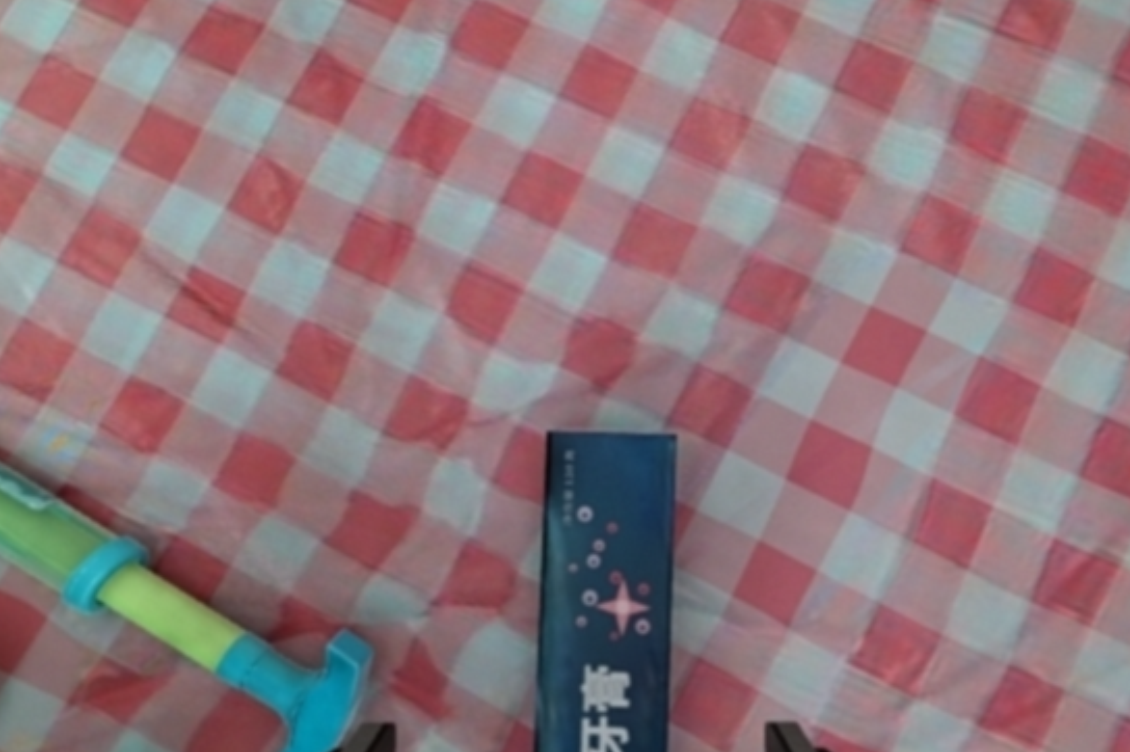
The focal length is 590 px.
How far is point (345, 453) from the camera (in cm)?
27.9
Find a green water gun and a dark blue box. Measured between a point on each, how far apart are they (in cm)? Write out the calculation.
Green water gun: at (34, 530), depth ≈ 24.9 cm
Dark blue box: at (607, 572), depth ≈ 23.5 cm
Difference across the image ≈ 24.0 cm
Depth difference = 24.9 − 23.5 = 1.4 cm
Total distance = √(difference across the image² + depth difference²) = √(24.0² + 1.4²) = 24.0 cm
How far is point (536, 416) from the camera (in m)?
0.279
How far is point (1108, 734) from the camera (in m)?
0.262
